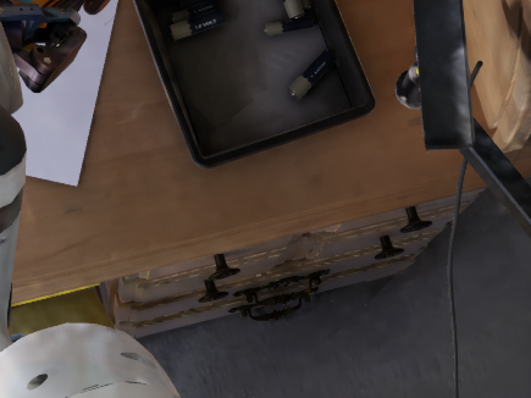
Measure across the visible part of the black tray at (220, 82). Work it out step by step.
True size: about 16.9 cm
Edges: (161, 82), (342, 18)
Size in pixels = sqrt((342 - 161)^2 + (82 - 18)^2) = 192 px
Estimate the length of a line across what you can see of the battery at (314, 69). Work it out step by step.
True size: about 5.2 cm
Edges: (291, 95), (331, 53)
Size in pixels = sqrt((331 - 291)^2 + (95 - 53)^2) = 58 px
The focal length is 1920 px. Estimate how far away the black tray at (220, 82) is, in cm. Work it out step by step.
Depth = focal length * true size / size in pixels = 1920 * 16.9 / 192 = 169.0 cm
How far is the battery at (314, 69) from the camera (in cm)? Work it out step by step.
Depth = focal length * true size / size in pixels = 1920 * 5.2 / 58 = 172.1 cm
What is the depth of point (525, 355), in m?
2.384
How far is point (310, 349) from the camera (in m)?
2.390
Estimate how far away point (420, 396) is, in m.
2.370
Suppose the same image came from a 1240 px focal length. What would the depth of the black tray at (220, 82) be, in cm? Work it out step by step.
Depth = focal length * true size / size in pixels = 1240 * 16.9 / 192 = 109.1 cm
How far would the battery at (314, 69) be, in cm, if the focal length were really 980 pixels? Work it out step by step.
Depth = focal length * true size / size in pixels = 980 * 5.2 / 58 = 87.9 cm
